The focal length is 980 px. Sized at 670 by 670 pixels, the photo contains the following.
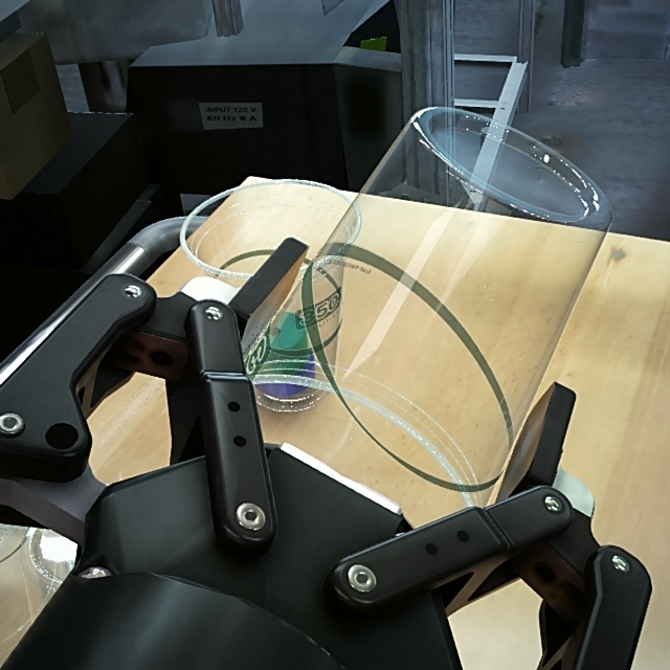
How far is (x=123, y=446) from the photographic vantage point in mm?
541

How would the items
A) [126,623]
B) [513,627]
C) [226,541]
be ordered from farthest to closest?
[513,627]
[226,541]
[126,623]

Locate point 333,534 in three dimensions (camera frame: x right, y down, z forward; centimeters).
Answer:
(0.0, 4.1, 20.2)

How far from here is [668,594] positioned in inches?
17.28

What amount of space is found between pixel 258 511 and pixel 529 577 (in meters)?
0.076

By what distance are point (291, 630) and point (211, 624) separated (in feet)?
0.042

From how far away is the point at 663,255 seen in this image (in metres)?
0.645

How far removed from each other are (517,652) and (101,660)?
1.010ft

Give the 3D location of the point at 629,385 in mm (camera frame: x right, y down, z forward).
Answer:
(165, 28, 549)

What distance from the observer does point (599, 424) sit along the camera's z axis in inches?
20.73

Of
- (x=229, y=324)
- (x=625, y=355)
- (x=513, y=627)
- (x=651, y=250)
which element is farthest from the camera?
(x=651, y=250)

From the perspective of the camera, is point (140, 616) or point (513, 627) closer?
point (140, 616)

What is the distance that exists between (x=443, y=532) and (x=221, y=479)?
48mm

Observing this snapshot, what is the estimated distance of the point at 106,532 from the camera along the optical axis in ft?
0.610

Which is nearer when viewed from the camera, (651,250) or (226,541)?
(226,541)

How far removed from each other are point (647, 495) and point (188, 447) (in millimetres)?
328

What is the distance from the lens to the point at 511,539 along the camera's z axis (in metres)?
0.213

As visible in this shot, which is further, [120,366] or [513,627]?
[513,627]

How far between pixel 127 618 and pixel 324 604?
48 millimetres

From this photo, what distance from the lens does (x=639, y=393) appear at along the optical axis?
0.543m

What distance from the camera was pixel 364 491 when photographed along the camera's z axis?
0.701 ft

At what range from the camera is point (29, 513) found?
19.9 cm

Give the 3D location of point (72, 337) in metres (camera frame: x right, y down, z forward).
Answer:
(-0.056, 0.001, 0.211)
